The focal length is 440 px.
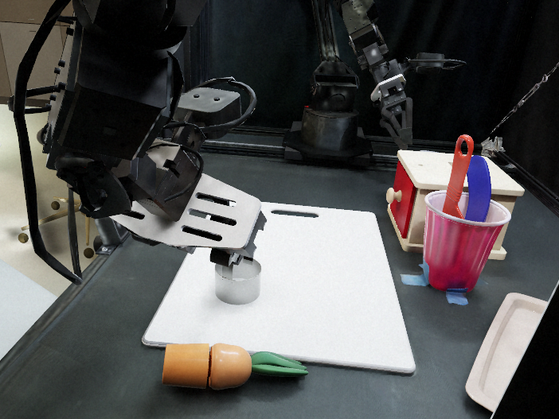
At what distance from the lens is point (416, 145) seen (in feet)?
3.764

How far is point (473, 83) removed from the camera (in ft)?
3.553

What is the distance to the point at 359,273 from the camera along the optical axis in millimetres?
587

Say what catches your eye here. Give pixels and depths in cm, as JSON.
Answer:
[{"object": "red cup", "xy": [464, 247], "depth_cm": 52.2}, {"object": "orange toy carrot", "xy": [233, 374], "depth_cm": 39.2}]

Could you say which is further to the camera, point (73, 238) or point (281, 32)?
point (281, 32)

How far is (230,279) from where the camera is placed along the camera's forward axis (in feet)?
1.626

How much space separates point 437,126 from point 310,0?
45.1 centimetres

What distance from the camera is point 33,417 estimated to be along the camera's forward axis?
0.370 m

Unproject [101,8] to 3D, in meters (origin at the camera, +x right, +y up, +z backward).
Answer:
(-0.065, 0.073, -0.160)

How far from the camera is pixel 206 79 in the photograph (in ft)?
3.644

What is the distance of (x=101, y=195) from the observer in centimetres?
27.7

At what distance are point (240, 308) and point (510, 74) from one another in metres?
0.906

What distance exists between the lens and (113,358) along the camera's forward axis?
17.08 inches

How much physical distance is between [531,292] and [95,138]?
584 mm

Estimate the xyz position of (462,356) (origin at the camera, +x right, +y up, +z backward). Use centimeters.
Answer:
(19.2, -15.5, -47.0)

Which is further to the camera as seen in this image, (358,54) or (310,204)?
(358,54)

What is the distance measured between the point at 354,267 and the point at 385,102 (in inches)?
12.89

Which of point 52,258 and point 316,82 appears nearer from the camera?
point 52,258
